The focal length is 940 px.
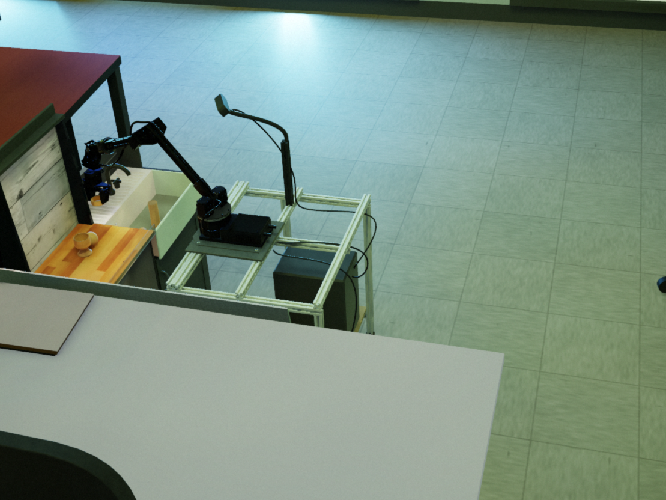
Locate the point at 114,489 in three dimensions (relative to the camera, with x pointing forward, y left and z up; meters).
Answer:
(1.278, 0.298, -0.326)

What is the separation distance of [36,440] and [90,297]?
0.95m

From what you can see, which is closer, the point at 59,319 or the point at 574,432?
the point at 59,319

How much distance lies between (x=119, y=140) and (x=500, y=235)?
162.4cm

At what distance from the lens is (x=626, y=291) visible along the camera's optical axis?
3.32 metres

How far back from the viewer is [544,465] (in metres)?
2.68

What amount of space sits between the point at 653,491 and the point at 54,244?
72.07 inches

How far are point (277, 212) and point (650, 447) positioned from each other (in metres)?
1.77

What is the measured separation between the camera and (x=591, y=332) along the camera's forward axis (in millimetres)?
3145

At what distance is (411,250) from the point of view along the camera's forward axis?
11.754 ft

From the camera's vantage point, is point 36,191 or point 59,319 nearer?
point 59,319

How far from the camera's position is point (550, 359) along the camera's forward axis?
9.987 ft

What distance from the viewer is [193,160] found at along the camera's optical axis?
4.25 m

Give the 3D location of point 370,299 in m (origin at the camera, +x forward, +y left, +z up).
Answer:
(2.988, -0.121, -0.158)

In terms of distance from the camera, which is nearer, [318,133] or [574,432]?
[574,432]

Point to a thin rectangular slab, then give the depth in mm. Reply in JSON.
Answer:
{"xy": [26, 308], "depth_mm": 2207}

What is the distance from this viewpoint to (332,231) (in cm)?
371.7

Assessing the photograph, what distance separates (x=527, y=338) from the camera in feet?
10.28
